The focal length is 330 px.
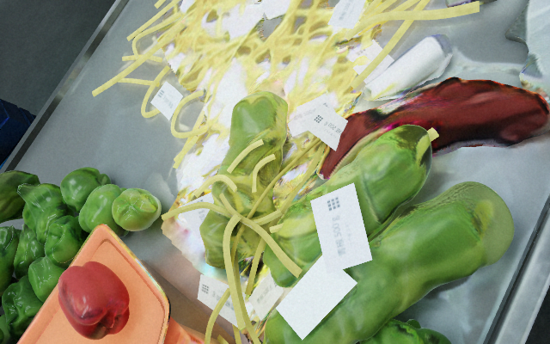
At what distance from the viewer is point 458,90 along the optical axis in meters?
0.393

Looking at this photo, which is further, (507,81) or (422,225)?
(507,81)

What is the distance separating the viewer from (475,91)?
1.247ft

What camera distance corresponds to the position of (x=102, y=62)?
88.4 cm

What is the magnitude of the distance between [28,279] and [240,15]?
0.643 meters

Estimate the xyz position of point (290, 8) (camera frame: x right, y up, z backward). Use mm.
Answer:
(30, 308, -618)

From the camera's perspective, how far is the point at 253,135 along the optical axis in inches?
17.86

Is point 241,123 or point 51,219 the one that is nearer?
point 241,123

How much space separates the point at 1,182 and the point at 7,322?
259 millimetres

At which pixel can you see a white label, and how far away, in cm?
(333, 123), 44.7 cm

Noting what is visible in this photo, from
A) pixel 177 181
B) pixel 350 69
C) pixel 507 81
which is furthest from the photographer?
pixel 177 181

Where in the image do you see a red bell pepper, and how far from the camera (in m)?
(81, 289), 0.359 m

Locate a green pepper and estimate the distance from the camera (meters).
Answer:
[143,204], 0.510 meters

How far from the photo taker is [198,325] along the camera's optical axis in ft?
1.339

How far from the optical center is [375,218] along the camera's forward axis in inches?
13.63

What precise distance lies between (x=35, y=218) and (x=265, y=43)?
552 millimetres

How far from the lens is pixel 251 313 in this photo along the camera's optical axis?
1.328 ft

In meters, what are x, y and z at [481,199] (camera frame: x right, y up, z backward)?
(0.202, -0.027, -0.321)

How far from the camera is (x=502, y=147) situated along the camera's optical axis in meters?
0.375

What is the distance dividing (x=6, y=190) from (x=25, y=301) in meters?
0.221
